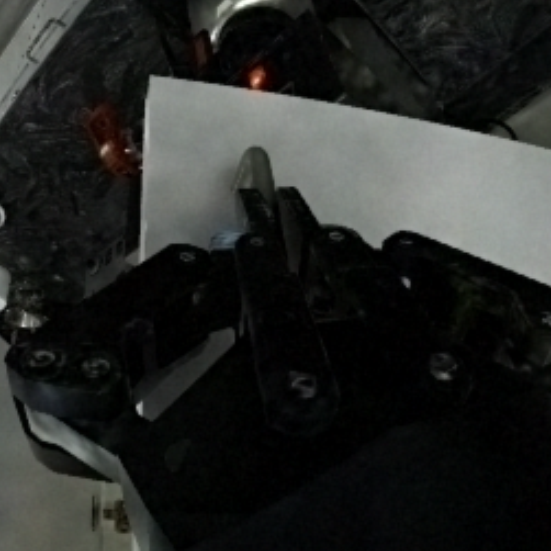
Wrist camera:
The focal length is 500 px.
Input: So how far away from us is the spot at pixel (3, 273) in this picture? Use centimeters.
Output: Close to 111.5 centimeters.
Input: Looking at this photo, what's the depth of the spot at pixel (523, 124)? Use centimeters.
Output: Roughly 77.9 centimeters.
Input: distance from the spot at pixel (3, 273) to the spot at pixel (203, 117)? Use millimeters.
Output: Close to 1091 millimeters.
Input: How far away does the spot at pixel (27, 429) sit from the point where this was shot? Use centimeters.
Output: Approximately 9.2 centimeters.
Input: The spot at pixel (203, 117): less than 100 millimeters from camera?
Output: no
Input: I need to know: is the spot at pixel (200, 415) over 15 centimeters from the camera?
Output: no
